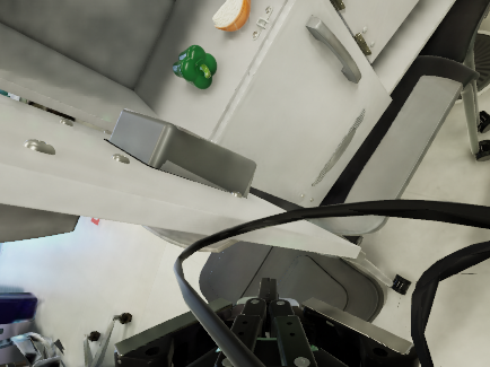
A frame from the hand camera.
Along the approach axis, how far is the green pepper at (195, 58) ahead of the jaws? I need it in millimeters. 189 mm
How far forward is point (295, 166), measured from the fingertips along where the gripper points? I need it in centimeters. 29.7 cm
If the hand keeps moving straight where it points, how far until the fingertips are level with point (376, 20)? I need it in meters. 0.251 m
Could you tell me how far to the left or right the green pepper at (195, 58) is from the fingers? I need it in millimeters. 91 mm left
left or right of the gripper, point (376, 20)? right
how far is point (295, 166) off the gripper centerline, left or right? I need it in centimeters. 4.2 cm right
